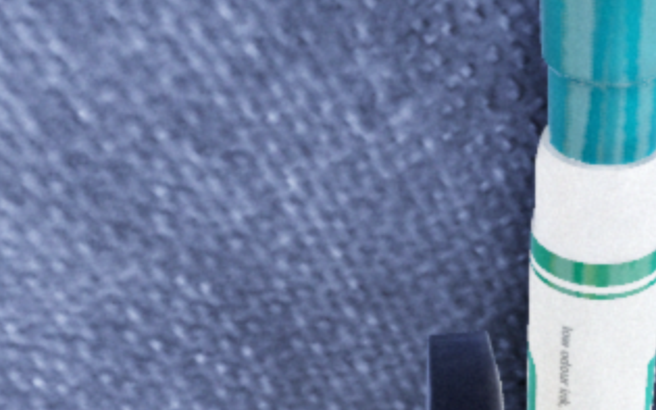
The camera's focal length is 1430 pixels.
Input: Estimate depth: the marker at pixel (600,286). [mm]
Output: 176
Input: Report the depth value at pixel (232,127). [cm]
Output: 18.5
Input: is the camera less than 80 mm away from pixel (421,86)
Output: No.
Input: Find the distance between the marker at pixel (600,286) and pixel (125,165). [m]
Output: 0.063
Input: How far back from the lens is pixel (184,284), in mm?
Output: 198
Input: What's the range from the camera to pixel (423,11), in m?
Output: 0.176
